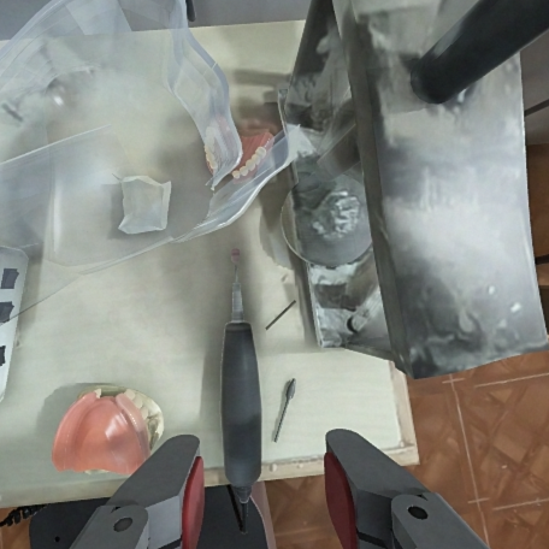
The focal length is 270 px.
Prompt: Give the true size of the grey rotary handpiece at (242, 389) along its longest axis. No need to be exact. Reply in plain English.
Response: 14 cm.

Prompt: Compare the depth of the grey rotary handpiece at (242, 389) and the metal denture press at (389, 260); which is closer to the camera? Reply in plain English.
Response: The metal denture press is nearer the lens.

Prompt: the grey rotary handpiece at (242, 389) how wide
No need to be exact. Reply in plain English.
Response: Somewhere near 3 cm.

